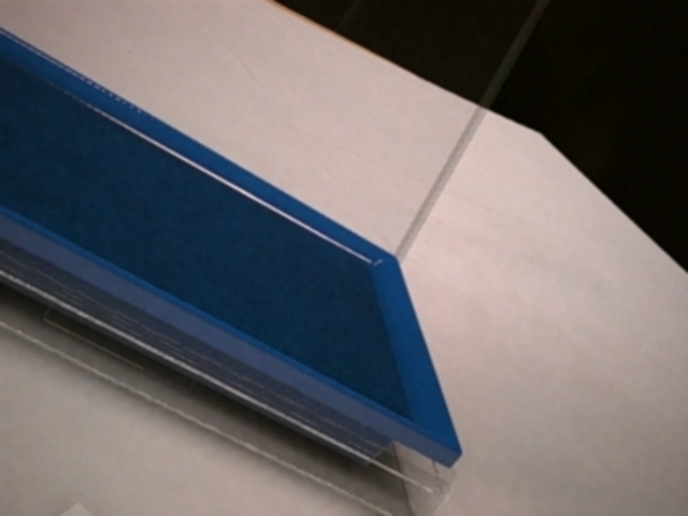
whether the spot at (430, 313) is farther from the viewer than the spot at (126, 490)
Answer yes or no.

Yes.

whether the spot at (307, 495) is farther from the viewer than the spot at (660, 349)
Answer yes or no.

No.

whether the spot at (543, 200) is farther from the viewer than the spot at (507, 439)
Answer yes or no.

Yes.

